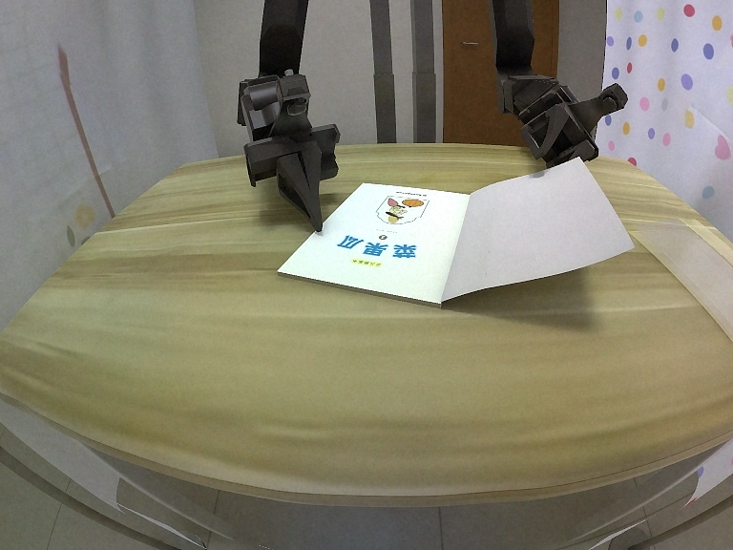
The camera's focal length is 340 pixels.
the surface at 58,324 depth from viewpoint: 24.8 cm
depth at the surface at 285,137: 31.9 cm
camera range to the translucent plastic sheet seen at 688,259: 25.1 cm
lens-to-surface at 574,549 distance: 54.1 cm
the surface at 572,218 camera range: 23.1 cm
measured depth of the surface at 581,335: 21.0 cm
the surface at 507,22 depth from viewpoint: 50.5 cm
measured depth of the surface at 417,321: 23.7 cm
